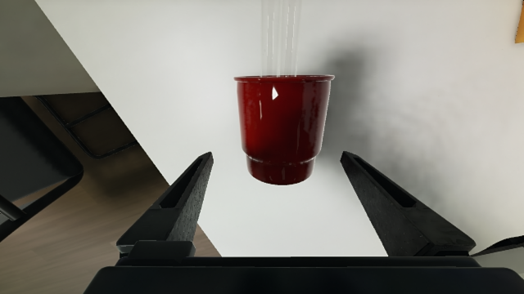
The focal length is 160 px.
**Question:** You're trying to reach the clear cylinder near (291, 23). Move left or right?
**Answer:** Right

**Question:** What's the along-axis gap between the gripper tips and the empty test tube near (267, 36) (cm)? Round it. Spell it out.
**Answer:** Eight centimetres

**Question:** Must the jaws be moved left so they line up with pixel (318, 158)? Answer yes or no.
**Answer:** No

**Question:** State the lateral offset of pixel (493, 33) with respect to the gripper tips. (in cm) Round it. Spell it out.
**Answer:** Right: twenty-one centimetres

